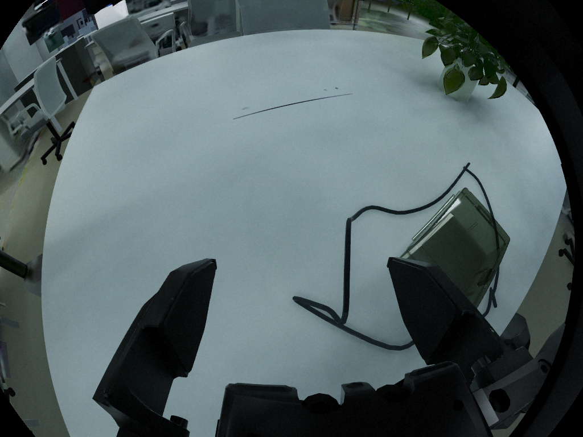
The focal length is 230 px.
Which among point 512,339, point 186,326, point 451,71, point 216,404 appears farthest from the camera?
point 451,71

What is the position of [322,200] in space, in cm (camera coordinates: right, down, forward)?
(4.4, -2.5, 32.5)

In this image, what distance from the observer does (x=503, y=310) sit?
23.7 centimetres

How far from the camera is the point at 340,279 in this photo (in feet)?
0.879

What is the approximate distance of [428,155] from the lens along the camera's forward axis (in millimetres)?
391

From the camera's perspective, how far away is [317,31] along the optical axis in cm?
81.5

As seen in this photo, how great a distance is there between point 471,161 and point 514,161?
0.245m

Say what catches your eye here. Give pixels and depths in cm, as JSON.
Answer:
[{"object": "green potted plant", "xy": [460, 82], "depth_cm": 48.0}]

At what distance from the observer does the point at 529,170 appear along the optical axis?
0.421m

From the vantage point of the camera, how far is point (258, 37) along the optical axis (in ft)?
2.380

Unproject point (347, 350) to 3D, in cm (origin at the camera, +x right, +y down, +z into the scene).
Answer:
(6.2, 14.7, 22.4)

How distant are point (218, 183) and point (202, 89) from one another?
327 millimetres

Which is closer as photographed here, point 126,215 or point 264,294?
point 264,294

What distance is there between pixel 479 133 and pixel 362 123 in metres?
0.386

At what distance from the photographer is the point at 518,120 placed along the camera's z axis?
0.596 meters

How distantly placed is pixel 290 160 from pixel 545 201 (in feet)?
2.331

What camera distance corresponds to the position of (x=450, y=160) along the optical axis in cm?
39.1

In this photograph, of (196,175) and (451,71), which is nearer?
(196,175)
